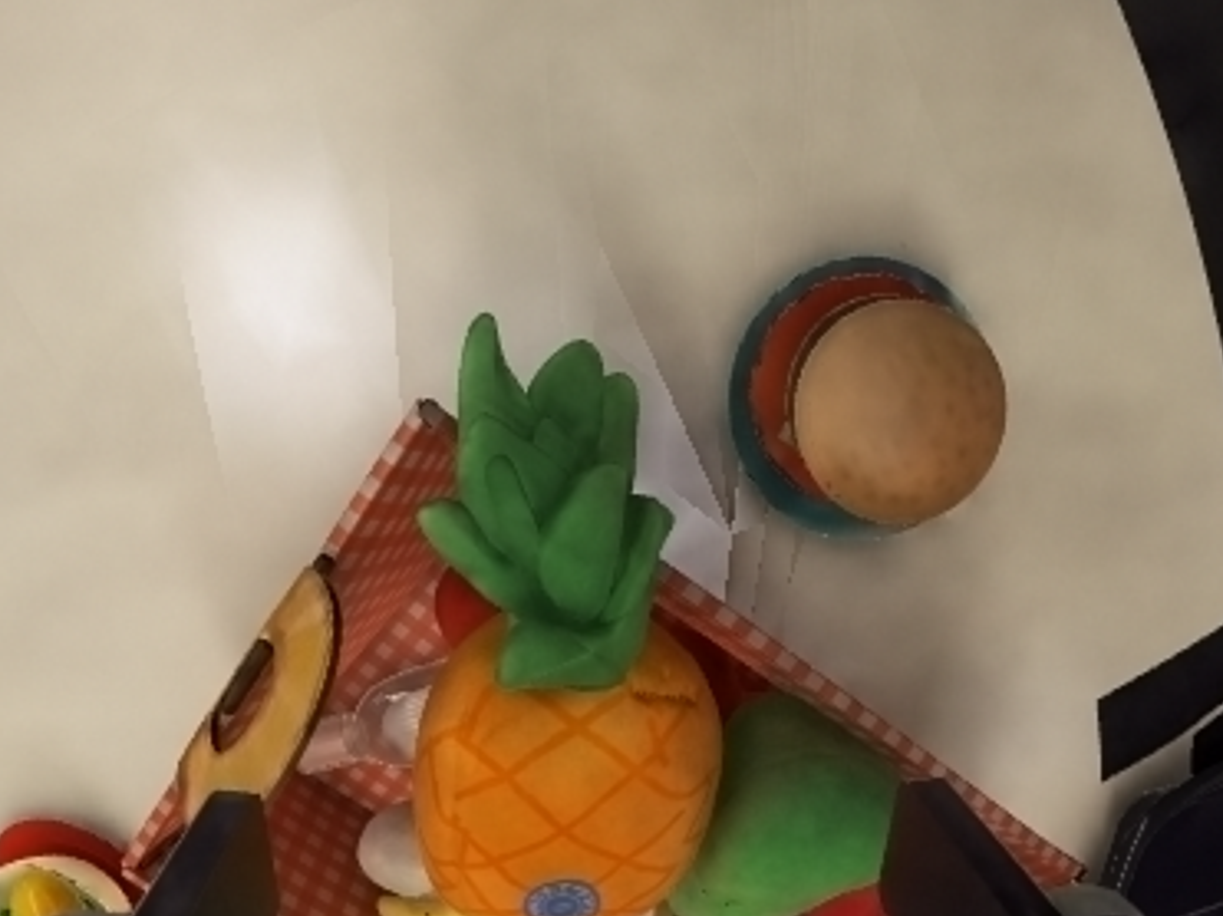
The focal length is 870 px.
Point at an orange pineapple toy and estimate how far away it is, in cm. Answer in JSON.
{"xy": [558, 749], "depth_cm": 18.8}
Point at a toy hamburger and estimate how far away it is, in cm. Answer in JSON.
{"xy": [918, 383], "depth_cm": 22.9}
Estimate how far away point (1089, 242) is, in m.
0.291
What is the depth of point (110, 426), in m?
0.303
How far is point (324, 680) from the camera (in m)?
0.182
